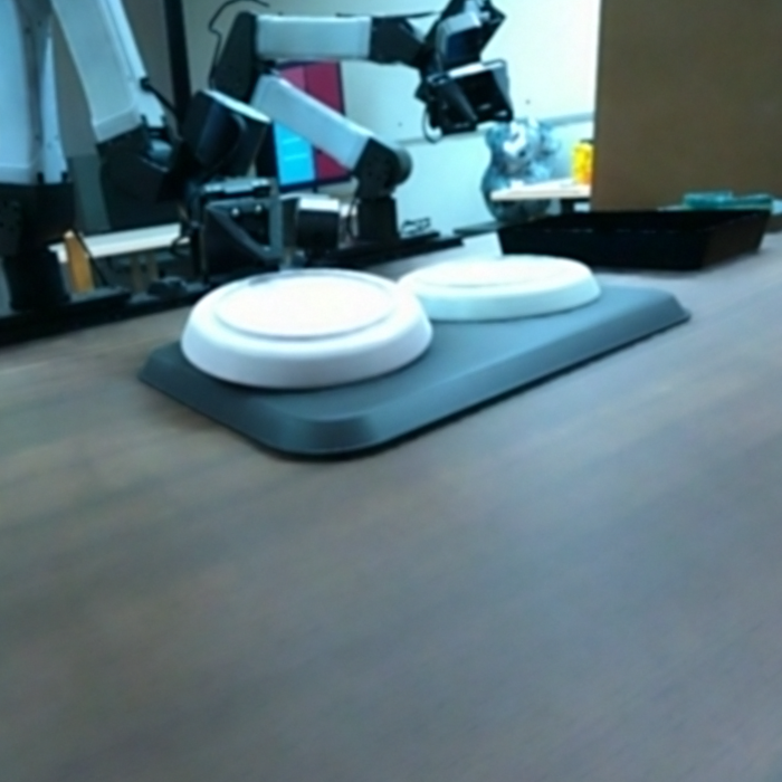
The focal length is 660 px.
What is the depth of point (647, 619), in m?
0.22
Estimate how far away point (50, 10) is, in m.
0.68
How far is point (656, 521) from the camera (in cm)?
26.8
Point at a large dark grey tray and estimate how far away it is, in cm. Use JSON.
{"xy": [380, 408], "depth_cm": 37.5}
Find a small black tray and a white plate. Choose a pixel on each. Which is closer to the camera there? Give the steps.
Small black tray: at (590, 240), depth ≈ 76.3 cm
White plate: at (247, 323), depth ≈ 46.0 cm
Depths: 46.0 < 76.3
Closer to the camera: white plate
